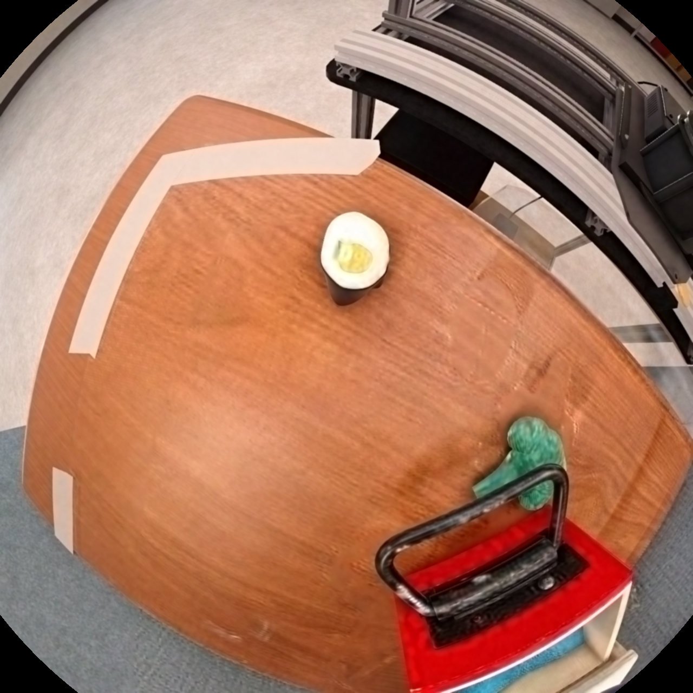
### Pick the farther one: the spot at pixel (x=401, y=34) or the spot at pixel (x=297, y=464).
I'd go with the spot at pixel (x=401, y=34).

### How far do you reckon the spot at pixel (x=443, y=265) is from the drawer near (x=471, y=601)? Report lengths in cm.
Roughly 17.1 centimeters in a straight line.

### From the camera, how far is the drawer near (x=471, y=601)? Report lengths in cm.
Close to 9.9 centimeters.

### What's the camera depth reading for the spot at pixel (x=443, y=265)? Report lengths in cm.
Maybe 14.8 centimeters.

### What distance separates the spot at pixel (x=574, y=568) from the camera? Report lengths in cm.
I'd estimate 8.8 centimeters.

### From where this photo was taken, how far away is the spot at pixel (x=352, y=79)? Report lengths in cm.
Depth: 18.7 centimeters.

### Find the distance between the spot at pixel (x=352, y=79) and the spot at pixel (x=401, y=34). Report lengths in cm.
My estimate is 9.9 centimeters.

